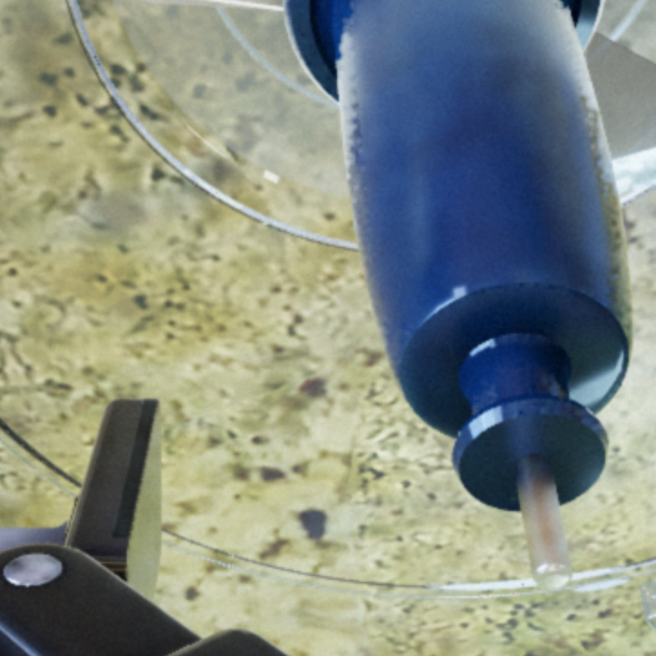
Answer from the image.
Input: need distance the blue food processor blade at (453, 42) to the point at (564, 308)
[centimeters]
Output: 5.6
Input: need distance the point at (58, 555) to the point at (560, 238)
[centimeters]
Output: 9.3
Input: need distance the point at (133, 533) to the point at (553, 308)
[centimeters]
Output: 7.6
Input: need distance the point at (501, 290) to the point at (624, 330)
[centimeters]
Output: 1.9
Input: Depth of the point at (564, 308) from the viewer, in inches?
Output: 7.0
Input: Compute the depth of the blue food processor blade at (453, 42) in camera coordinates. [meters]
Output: 0.211
